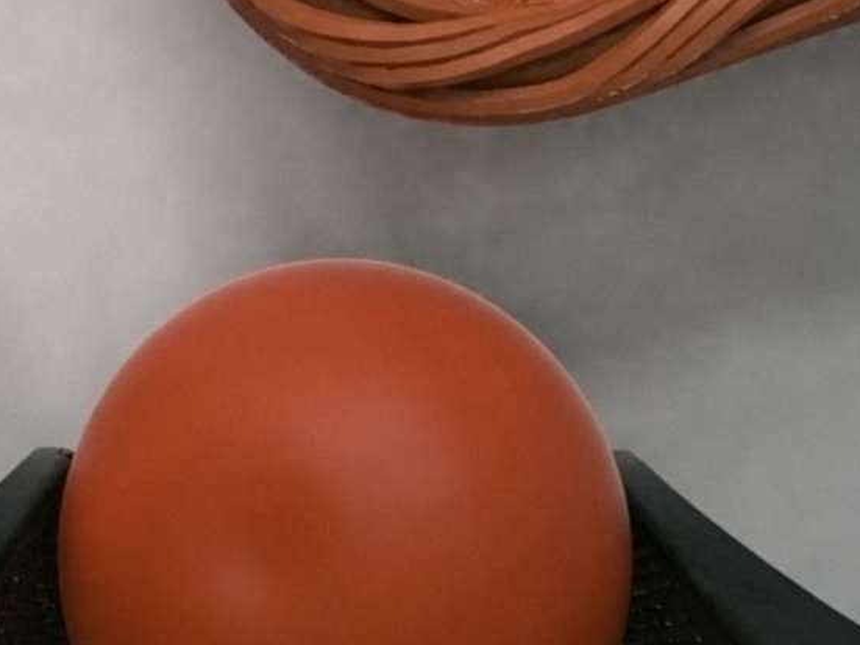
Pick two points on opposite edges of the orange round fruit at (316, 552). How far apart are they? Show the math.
True size ≈ 5.9 cm
Opposite edges: (57, 552), (631, 552)
Size in the image = 631 - 57 = 574 px
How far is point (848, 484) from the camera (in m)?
0.165
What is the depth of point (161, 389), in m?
0.099
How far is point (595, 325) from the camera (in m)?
0.160
